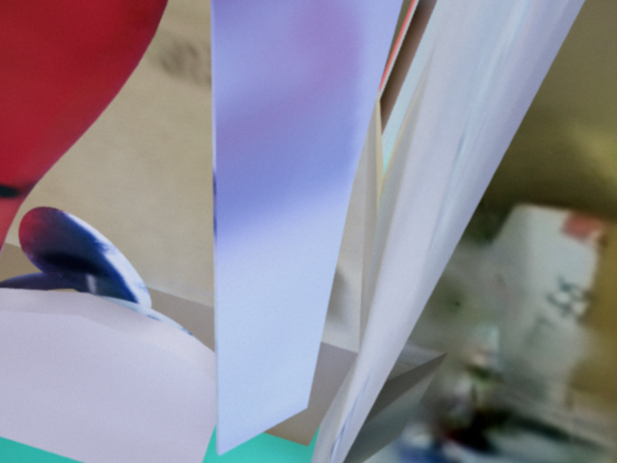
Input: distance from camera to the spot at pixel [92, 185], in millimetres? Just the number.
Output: 573
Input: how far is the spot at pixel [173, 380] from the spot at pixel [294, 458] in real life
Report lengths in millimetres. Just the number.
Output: 100
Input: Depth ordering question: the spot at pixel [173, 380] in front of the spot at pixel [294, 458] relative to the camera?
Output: yes
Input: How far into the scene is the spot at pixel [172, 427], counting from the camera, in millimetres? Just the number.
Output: 556
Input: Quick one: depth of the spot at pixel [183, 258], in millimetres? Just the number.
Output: 565
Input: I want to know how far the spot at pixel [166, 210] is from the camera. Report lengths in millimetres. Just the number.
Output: 574
